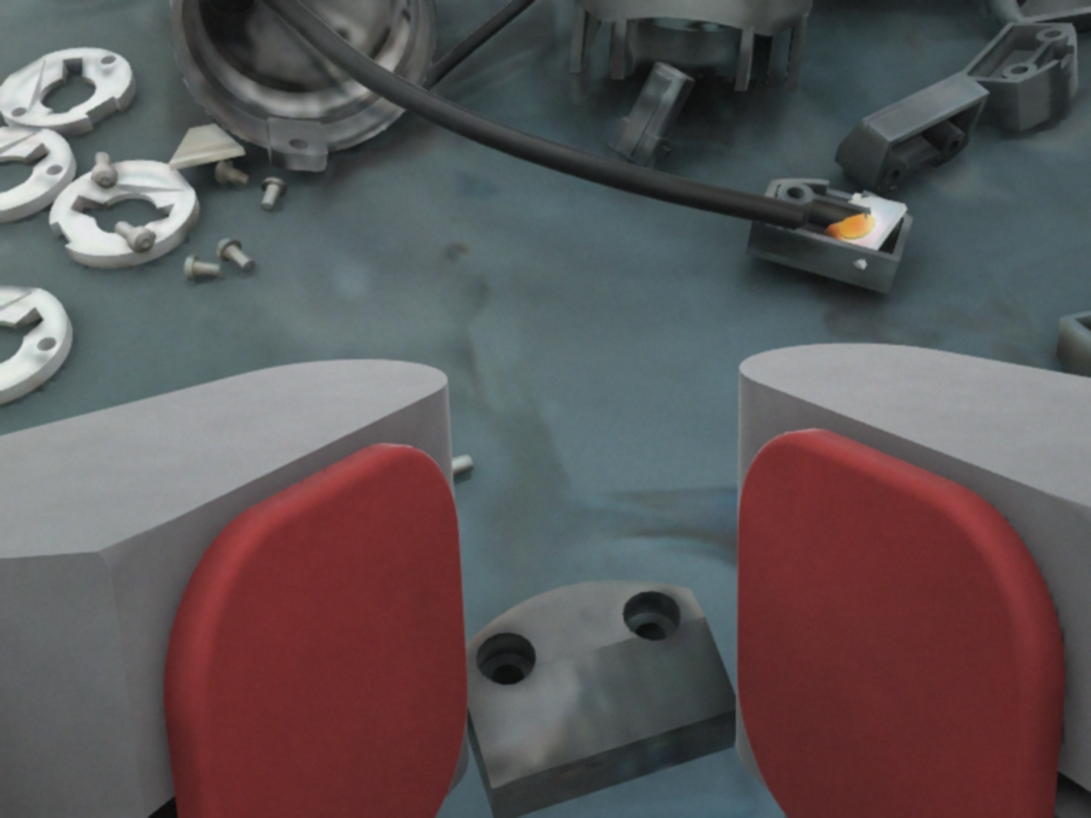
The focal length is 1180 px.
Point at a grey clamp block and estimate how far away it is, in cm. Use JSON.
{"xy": [560, 695], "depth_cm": 10.3}
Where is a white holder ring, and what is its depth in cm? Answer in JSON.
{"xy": [94, 64], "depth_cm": 23.1}
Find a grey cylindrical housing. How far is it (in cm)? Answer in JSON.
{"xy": [243, 68], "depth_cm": 21.5}
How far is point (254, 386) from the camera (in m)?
0.094
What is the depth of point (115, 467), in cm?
7.4
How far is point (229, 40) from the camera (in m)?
0.211
